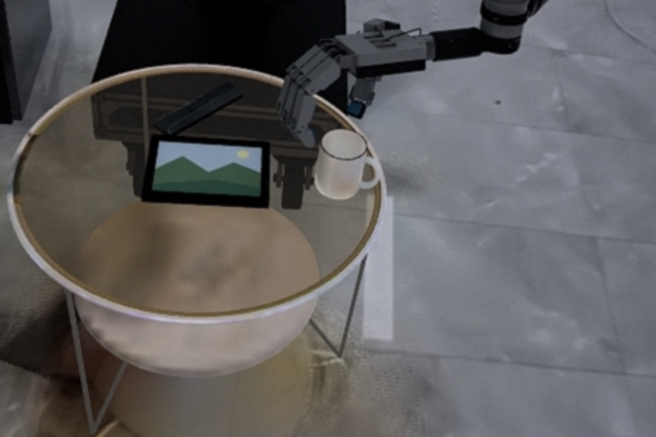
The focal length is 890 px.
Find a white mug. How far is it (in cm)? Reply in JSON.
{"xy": [348, 166], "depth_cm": 144.0}
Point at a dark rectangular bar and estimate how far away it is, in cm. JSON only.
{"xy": [207, 101], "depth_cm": 159.5}
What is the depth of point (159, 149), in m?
1.500
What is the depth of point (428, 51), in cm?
136.4
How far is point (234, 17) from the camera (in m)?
2.002
